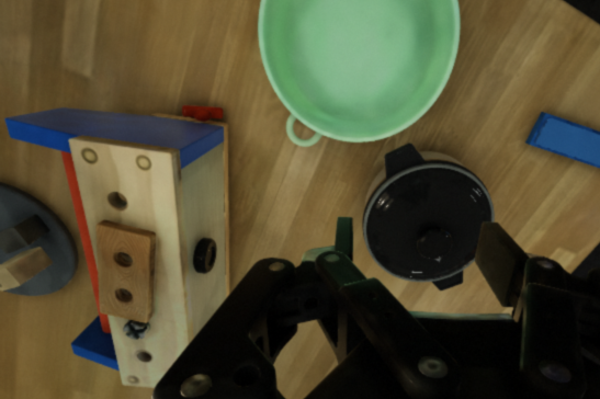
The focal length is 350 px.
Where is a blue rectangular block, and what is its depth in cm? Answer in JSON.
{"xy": [592, 149], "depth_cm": 34.5}
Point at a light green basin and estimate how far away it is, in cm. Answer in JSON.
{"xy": [321, 13], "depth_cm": 30.5}
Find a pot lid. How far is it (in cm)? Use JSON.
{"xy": [426, 211], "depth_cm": 31.4}
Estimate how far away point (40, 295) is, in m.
0.440
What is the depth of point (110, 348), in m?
0.370
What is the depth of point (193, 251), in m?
0.310
